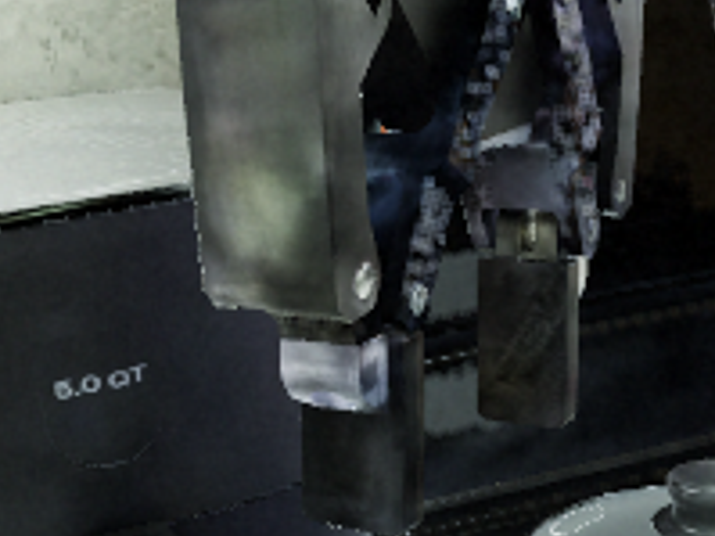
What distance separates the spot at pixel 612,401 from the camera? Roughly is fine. 80 centimetres
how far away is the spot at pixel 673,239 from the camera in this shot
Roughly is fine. 79 centimetres
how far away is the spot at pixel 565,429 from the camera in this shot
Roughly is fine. 79 centimetres
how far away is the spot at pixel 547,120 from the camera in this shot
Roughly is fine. 29 centimetres
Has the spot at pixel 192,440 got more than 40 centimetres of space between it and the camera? yes
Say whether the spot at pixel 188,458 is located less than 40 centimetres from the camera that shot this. no
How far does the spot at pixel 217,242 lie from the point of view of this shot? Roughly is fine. 22 centimetres
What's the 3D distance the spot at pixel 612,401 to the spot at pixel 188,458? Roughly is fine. 33 centimetres
